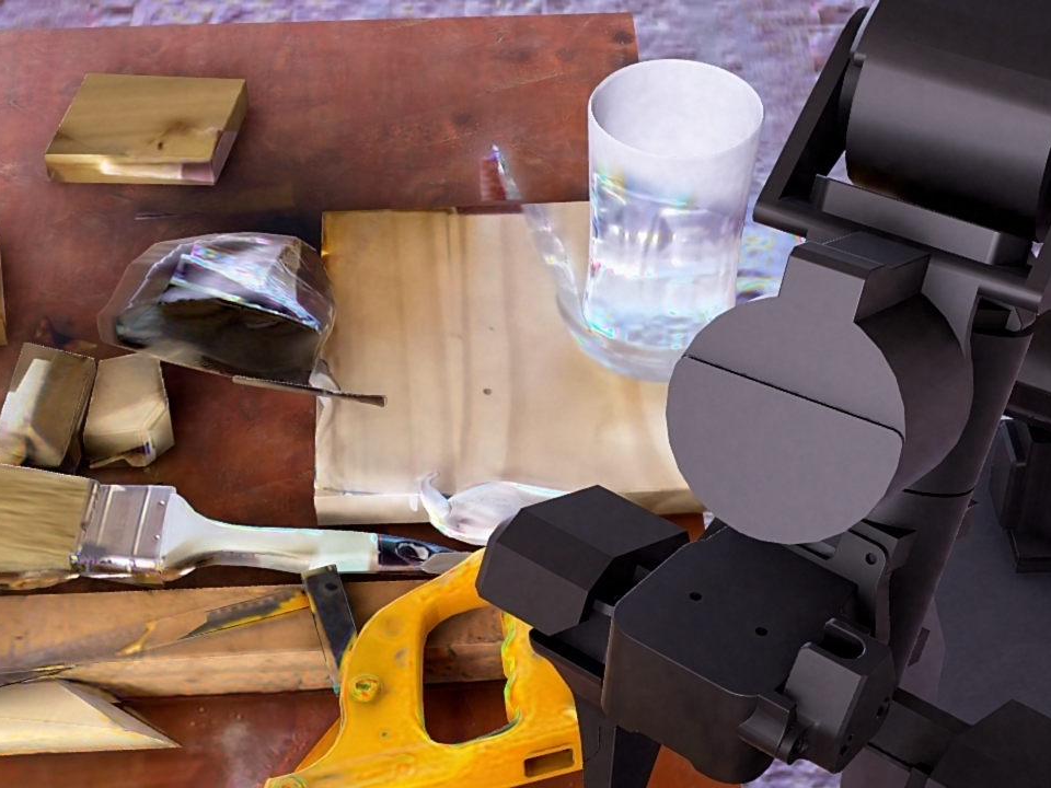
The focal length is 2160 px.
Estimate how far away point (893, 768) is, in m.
1.04
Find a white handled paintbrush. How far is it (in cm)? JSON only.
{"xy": [58, 512], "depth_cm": 92.0}
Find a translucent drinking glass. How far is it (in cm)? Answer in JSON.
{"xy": [681, 218], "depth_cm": 95.3}
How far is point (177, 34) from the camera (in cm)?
126.9
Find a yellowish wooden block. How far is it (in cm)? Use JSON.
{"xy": [171, 131], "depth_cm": 116.3}
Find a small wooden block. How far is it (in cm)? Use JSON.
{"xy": [140, 418], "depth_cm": 97.9}
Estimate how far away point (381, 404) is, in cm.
94.6
